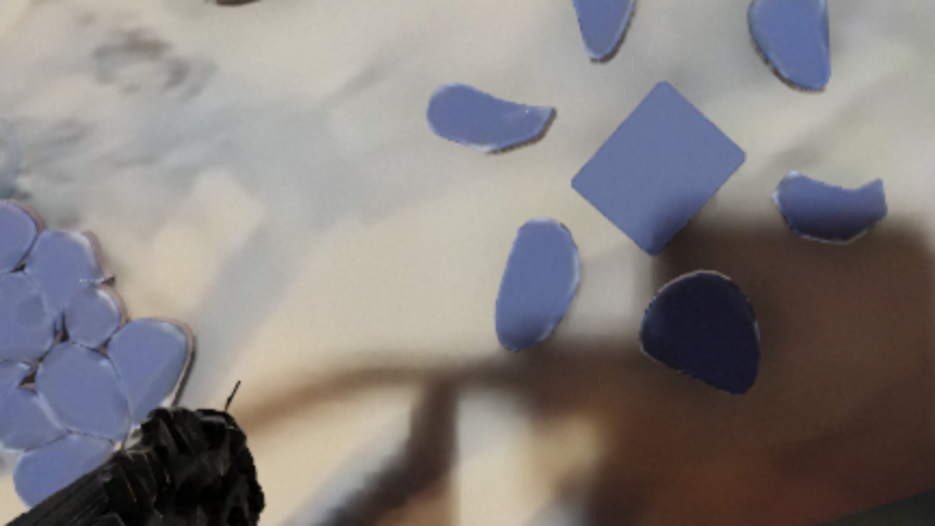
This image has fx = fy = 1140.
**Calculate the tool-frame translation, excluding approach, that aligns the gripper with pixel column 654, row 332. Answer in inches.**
The in-plane displacement from the gripper axis to pixel column 654, row 332 amounts to 0.1 inches to the right and 1.5 inches down.

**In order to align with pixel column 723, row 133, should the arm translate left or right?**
Horizontally, pixel column 723, row 133 is offset from the gripper to the right.

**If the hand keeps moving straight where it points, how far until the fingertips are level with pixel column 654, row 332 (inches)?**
The fingertips would come level with pixel column 654, row 332 after a forward move of 2.8 inches.

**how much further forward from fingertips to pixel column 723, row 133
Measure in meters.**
Pixel column 723, row 133 lies ahead of the gripper tips, along the gripper axis, by 0.083 meters.

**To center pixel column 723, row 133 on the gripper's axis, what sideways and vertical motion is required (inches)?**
In the gripper's own frame, pointing the fingers straight at pixel column 723, row 133 calls for a shift of 0.5 inches to the right and 0.4 inches down.

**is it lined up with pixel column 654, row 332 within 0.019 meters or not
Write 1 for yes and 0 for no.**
0

